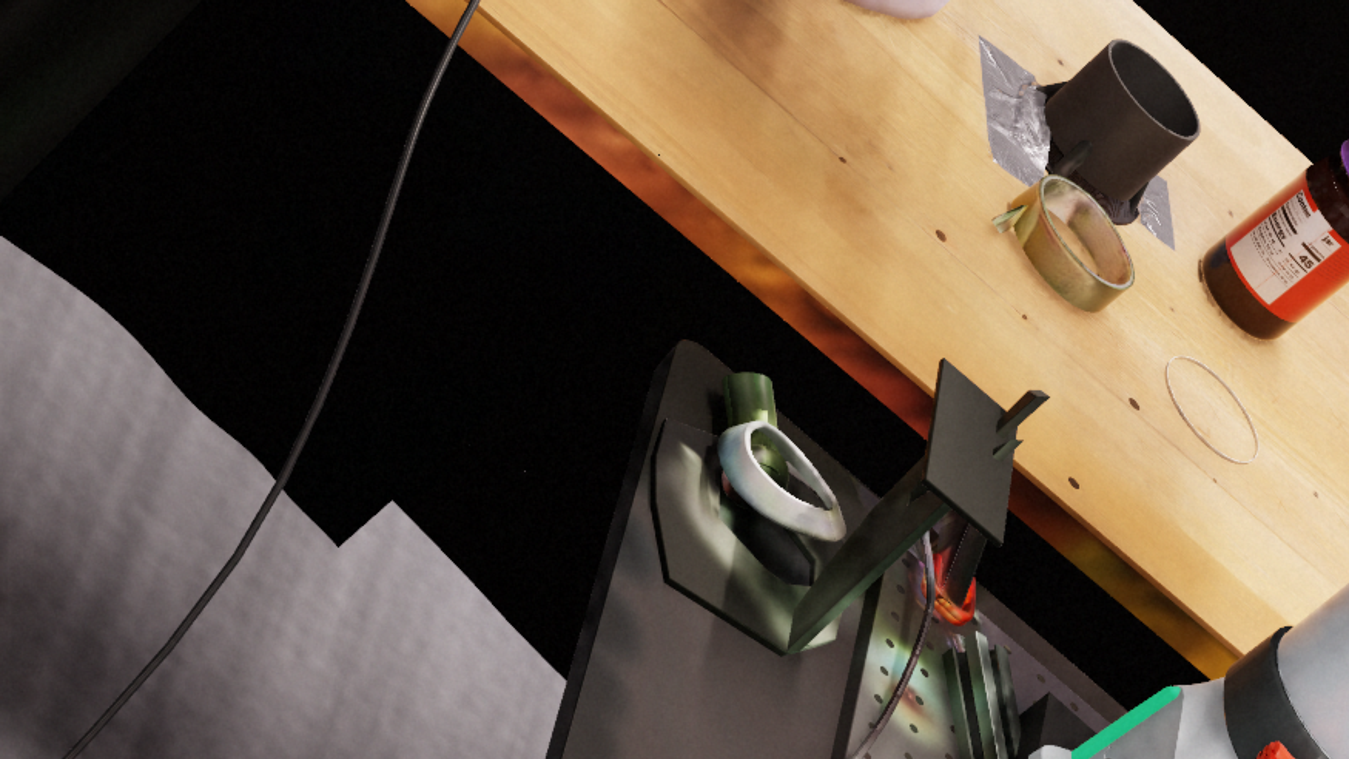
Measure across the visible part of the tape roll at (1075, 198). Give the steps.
Physical size ~ 8.4 cm
Edge pixels: (1023, 191), (1120, 294)
Size in the image = sqrt((1120 - 1023)**2 + (294 - 191)**2) = 141 px
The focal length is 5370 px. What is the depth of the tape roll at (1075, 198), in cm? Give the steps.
Distance = focal length * physical size / size in the image = 5370 * 8.4 / 141 = 319.9 cm
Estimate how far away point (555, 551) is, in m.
4.16
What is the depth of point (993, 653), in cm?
284.1
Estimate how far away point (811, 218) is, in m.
3.02
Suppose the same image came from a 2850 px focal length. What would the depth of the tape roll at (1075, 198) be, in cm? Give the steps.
Distance = focal length * physical size / size in the image = 2850 * 8.4 / 141 = 169.8 cm
